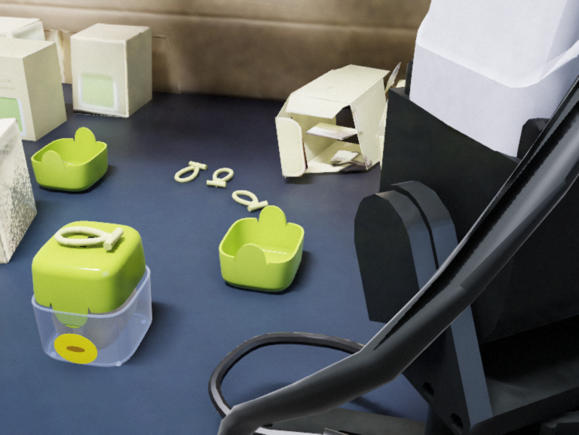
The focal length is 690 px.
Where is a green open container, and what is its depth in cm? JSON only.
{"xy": [264, 246], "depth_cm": 40.5}
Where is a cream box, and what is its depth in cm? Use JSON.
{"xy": [115, 87], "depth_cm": 59.0}
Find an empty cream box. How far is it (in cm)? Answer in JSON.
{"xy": [317, 121], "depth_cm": 53.6}
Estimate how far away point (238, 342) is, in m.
0.334
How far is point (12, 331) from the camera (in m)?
0.337
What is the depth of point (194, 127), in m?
0.585
